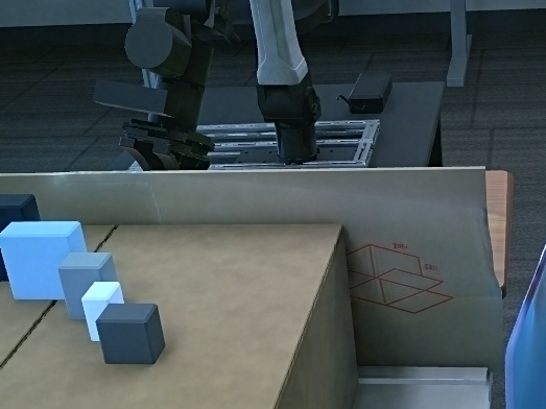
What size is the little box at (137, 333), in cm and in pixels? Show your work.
True size ≈ 5.3 cm
Edge pixels: (98, 333), (162, 333)
Size in pixels = 162 − 98 = 64 px
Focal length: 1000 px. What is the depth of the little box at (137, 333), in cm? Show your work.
Distance from the camera = focal length × true size / size in pixels = 1000 × 5.3 / 64 = 82.8 cm
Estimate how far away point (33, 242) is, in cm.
92.1
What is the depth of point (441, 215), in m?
1.037
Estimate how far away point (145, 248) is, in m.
1.032
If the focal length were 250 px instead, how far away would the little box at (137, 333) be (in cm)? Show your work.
Distance from the camera = focal length × true size / size in pixels = 250 × 5.3 / 64 = 20.7 cm
